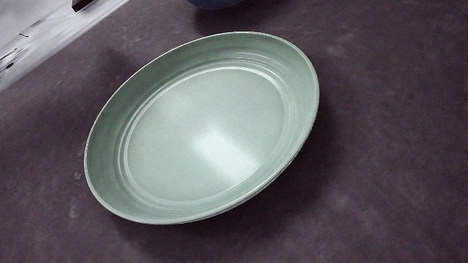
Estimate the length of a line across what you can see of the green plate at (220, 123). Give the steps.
Actual span ≈ 19.4 cm
Edges: (88, 185), (316, 72)
Span in the image = √((316 - 88)² + (185 - 72)²) = 254 px
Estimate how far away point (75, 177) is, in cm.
24.4
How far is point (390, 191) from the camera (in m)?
0.147
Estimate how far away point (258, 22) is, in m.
0.290
